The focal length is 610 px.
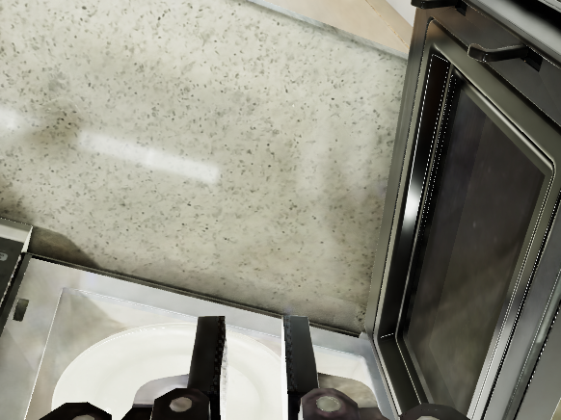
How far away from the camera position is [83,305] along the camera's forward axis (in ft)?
1.85

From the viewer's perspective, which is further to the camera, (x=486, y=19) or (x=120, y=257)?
(x=120, y=257)

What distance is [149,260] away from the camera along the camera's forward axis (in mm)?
610

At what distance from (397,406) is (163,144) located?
12.59 inches

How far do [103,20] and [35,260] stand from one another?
23.5cm

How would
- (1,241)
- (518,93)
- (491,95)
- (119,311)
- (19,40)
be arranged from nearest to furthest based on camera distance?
(518,93) < (491,95) < (19,40) < (1,241) < (119,311)

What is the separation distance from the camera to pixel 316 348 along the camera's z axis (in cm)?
62.9

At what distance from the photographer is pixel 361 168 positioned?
579 mm

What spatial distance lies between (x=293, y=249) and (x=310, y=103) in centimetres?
16.0

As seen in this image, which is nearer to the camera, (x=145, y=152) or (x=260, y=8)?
(x=260, y=8)

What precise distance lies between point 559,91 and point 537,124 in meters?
0.02

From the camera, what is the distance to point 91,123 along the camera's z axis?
1.718ft

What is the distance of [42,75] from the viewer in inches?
19.52

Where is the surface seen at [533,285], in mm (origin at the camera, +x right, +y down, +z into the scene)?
(132, 39, 322)

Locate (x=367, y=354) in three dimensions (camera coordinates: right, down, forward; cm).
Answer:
(9.3, 15.5, 65.0)

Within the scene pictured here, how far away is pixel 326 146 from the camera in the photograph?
562 mm

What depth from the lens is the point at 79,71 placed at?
498mm

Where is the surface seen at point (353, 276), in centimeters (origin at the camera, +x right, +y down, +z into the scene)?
(7.8, 7.2, 65.1)

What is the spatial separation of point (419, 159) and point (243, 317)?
0.797 ft

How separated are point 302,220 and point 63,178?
9.12 inches

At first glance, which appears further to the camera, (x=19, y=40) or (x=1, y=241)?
(x=1, y=241)

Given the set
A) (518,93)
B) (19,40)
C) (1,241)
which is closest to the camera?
(518,93)

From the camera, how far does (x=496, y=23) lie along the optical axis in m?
0.35
